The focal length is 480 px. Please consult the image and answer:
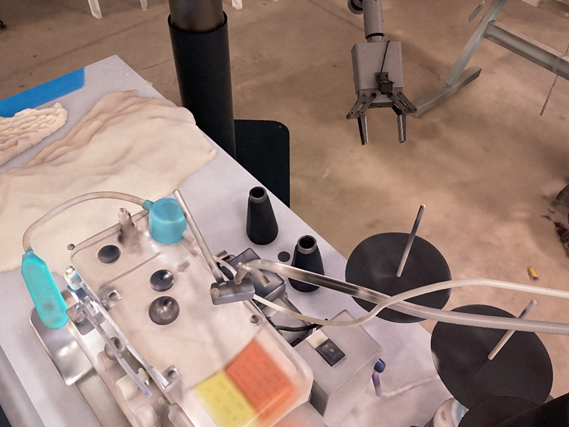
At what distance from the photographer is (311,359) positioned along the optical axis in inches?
19.31

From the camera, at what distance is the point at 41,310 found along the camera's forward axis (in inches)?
19.57

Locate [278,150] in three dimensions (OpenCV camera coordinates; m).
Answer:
(-0.021, -0.229, 1.760)

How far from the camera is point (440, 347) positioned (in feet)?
1.787

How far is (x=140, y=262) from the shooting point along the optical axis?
0.518m

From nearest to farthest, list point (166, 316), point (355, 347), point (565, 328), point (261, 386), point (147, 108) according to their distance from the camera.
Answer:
point (565, 328) → point (261, 386) → point (166, 316) → point (355, 347) → point (147, 108)

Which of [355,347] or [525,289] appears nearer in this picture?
[525,289]

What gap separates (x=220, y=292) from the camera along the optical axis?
0.394m

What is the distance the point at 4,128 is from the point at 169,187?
383 mm

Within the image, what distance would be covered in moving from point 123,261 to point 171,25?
0.893 meters

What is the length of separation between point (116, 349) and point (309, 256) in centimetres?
34.3

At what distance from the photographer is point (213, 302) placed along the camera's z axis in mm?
395

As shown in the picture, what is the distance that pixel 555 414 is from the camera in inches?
13.30

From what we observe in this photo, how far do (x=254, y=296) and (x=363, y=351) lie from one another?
14.0 centimetres

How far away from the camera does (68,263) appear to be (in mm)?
798

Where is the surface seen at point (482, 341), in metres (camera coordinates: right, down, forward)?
(0.226, 0.146, 0.548)

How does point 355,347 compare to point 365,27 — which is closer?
point 355,347

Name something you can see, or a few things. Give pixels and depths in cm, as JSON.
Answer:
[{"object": "black thread cone", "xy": [258, 226], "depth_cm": 80.0}, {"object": "cream shirt", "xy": [41, 123], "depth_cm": 99.2}]
